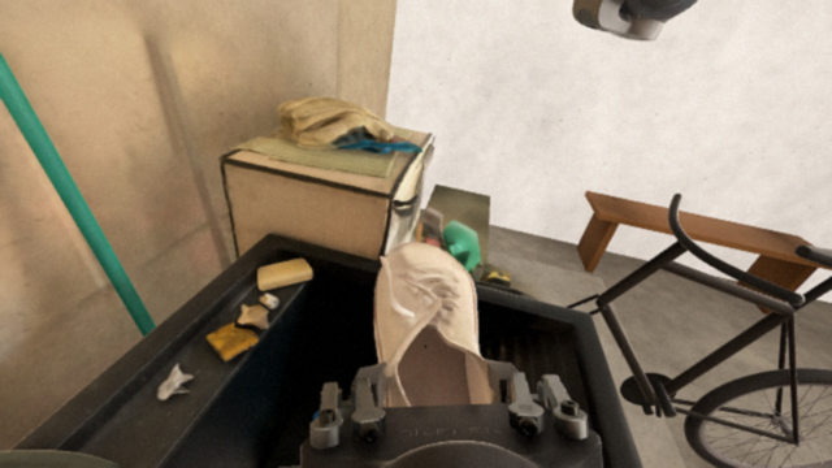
the small whitish scrap near (167, 386) from fingertips, gripper axes (centimetres): left 30.5, down 8.0, forward 18.2
